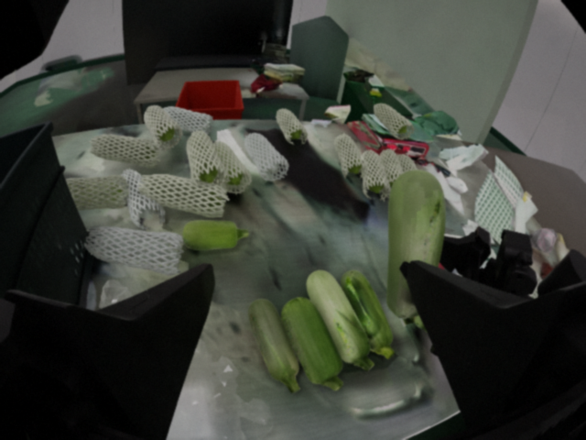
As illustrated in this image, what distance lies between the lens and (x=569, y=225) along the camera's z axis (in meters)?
1.023

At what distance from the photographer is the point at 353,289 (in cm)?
54.4

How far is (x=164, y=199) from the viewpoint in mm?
623

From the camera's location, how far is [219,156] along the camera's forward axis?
2.625 ft

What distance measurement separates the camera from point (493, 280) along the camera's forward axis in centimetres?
23.1

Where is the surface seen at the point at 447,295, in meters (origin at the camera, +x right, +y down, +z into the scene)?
(0.052, 0.026, 0.080)

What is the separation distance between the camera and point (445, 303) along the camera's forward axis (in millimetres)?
80

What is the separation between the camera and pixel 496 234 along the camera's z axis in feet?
2.642

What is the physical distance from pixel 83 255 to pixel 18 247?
254 millimetres

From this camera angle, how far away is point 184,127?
0.998 metres

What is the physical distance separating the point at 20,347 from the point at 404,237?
28.1 centimetres

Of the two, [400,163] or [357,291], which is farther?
[400,163]

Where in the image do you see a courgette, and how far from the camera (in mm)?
(411,200), 239 mm

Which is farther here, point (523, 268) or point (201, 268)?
point (523, 268)

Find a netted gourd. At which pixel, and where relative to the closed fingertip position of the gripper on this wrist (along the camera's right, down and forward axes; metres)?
(129, 148), offset (-0.506, -0.239, 0.596)

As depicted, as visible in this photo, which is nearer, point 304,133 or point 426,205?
point 426,205

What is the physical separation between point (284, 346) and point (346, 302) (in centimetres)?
14.9

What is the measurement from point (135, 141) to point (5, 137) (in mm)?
442

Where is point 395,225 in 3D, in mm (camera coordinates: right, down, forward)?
(104, 6, 265)
